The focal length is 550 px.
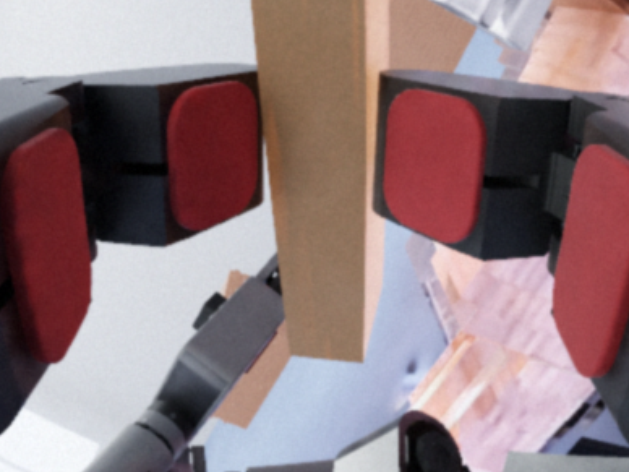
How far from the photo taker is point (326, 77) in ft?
0.43

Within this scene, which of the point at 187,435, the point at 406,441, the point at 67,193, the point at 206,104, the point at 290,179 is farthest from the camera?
the point at 187,435

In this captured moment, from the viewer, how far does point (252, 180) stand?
0.468 feet

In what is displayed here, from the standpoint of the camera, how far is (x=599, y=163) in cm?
7.5

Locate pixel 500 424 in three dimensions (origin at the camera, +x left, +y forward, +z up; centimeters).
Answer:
(-25.6, 71.4, -26.9)

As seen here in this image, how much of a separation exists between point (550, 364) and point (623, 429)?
670 mm

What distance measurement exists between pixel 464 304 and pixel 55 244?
62.8 cm

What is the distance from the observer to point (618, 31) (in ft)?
1.60

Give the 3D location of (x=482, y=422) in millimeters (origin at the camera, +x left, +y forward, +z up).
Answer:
(-228, 710, -262)

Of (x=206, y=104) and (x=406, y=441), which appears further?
(x=406, y=441)

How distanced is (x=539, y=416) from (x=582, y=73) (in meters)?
0.47

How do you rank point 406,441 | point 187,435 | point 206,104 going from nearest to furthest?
point 206,104
point 406,441
point 187,435

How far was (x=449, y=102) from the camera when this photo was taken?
0.12 metres

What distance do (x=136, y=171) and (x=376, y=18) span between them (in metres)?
0.07

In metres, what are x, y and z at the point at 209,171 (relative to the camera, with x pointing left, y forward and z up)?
(0.025, 0.128, 0.015)

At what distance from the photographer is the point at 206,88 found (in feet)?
0.39

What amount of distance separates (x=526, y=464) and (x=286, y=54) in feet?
1.24

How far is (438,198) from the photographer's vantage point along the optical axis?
0.411 feet

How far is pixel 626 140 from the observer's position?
2.83 inches

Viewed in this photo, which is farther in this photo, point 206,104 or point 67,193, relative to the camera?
point 206,104

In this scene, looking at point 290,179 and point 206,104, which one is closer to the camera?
point 206,104

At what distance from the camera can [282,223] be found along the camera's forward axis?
0.538ft

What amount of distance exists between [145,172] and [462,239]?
0.07 metres
